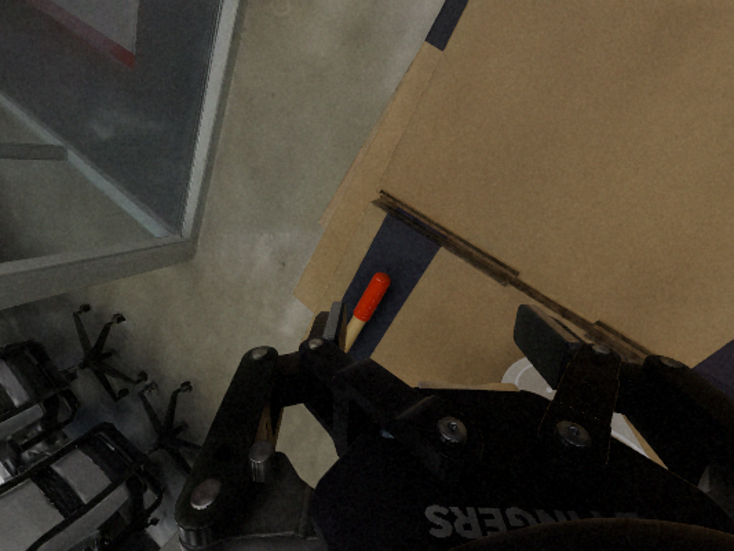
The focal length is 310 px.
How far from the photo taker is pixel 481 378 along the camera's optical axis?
0.864ft

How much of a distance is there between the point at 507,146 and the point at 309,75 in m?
1.006

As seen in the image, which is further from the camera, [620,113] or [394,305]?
[394,305]

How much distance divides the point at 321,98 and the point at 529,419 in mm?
1121

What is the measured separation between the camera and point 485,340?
254mm

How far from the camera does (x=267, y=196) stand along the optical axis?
1203 millimetres

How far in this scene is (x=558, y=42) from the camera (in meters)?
0.188

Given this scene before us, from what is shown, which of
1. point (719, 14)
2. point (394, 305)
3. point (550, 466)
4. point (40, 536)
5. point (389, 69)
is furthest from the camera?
point (40, 536)

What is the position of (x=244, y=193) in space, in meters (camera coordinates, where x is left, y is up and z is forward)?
(0.504, 0.334, 1.250)

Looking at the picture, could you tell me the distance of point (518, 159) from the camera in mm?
213

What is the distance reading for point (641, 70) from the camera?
178mm

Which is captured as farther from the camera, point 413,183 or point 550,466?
point 413,183

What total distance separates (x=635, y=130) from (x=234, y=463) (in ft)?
0.837

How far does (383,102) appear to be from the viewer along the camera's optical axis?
3.031 ft

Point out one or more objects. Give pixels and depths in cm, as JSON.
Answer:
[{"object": "chair", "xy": [65, 515], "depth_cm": 127.4}]

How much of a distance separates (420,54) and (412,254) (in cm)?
21.5

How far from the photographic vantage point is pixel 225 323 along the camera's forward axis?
60.39 inches

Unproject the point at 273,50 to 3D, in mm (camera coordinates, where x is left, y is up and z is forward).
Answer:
(316, 753, 1026)
